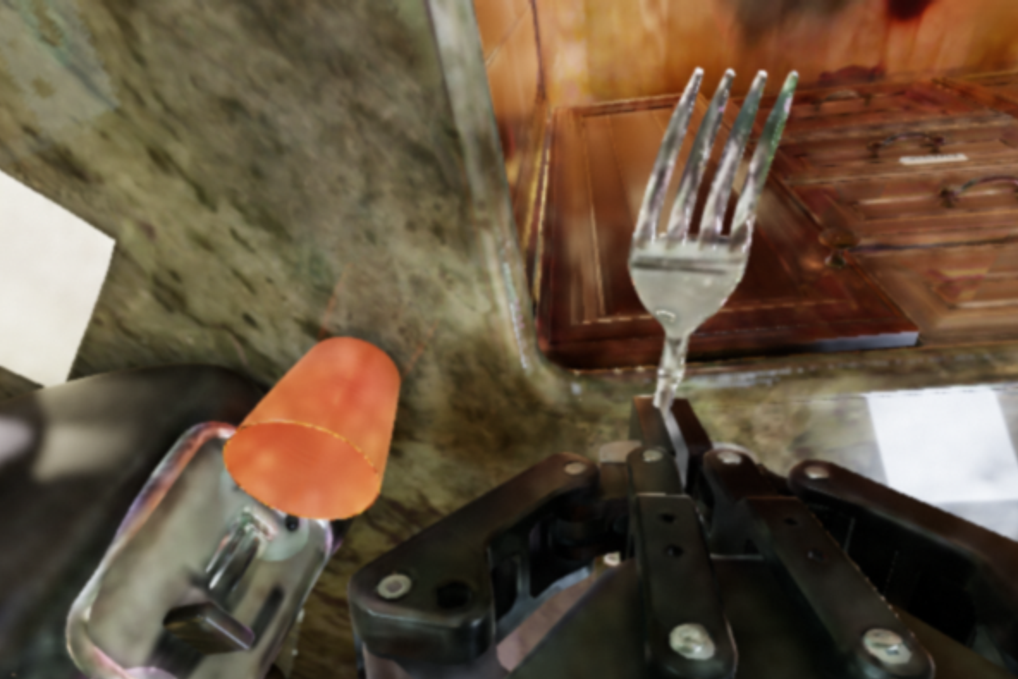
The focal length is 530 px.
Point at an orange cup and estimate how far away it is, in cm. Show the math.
Position in the image: (341, 397)
Opposite edges: (268, 506), (395, 365)
Size in pixels = sqrt((395 - 268)^2 + (506 - 365)^2) = 190 px
Physical size: about 10.2 cm
Depth = focal length * physical size / size in pixels = 530 * 10.2 / 190 = 28.5 cm
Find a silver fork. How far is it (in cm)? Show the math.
Position in the image: (686, 281)
Opposite edges: (637, 221), (747, 251)
Size in pixels = sqrt((747 - 637)^2 + (251 - 221)^2) = 114 px
Physical size: about 2.9 cm
Depth = focal length * physical size / size in pixels = 530 * 2.9 / 114 = 13.5 cm
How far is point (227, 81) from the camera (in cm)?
23.1
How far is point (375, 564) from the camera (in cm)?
8.7
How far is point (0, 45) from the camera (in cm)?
22.5
